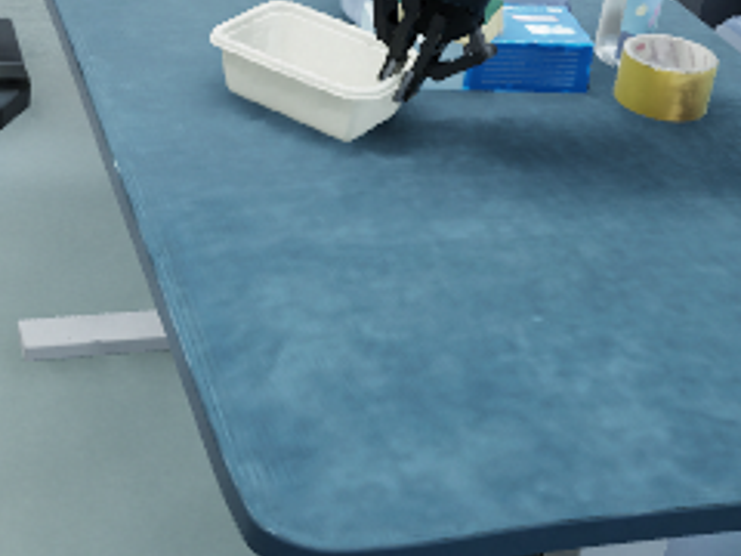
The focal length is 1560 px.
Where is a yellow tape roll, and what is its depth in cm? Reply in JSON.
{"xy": [668, 94], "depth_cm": 149.5}
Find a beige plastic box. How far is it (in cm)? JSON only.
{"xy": [297, 72], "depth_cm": 140.1}
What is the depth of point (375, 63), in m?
1.482
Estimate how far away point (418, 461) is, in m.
1.028
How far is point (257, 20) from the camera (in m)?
1.514
